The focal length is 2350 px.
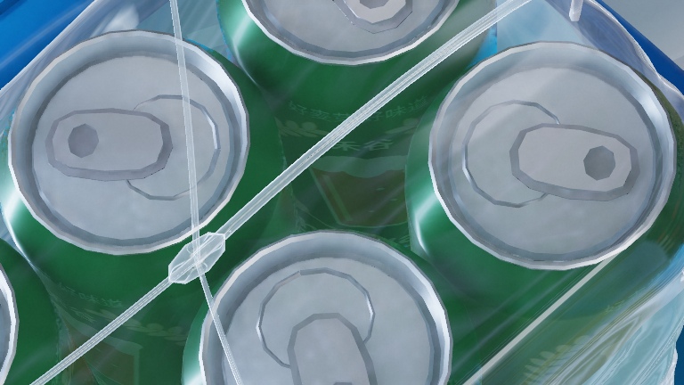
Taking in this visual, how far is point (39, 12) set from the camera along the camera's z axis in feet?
2.182

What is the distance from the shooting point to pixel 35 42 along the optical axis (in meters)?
0.664

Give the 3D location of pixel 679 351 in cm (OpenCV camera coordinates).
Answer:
(10.5, 5.0, 73.2)

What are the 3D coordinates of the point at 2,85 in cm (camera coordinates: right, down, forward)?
(-9.6, -3.0, 66.3)

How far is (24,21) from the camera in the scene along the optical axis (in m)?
0.664

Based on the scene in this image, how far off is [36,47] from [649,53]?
172 millimetres

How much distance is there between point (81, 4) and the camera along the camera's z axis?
0.667m

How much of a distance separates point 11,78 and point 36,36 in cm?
1.4

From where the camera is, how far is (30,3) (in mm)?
667

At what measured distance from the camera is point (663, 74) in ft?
2.122

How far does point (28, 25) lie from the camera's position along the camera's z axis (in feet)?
2.178

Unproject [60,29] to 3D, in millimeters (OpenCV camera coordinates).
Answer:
(-80, -46, 665)

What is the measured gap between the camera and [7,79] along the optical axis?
663mm

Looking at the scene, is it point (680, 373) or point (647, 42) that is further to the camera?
point (680, 373)

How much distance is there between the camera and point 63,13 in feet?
2.184

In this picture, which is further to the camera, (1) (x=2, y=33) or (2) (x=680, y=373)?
(2) (x=680, y=373)

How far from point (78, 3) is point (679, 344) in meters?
0.214

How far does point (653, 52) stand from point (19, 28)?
0.584 ft

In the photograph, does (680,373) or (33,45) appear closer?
(33,45)
